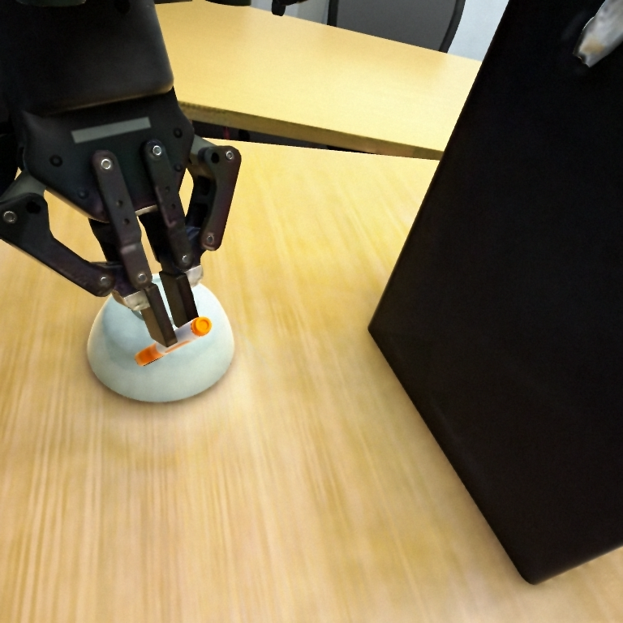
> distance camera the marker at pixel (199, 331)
Roughly 9.3 inches
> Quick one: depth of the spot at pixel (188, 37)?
Roughly 41.2 inches
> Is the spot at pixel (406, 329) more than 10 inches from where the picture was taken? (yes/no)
Yes
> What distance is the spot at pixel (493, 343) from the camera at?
Roughly 13.9 inches
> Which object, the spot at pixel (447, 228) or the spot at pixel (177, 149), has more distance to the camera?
The spot at pixel (447, 228)
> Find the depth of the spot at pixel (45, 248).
Roughly 8.0 inches
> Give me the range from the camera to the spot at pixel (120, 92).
Roughly 7.5 inches
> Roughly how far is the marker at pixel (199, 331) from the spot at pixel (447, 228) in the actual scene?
Roughly 9.2 inches
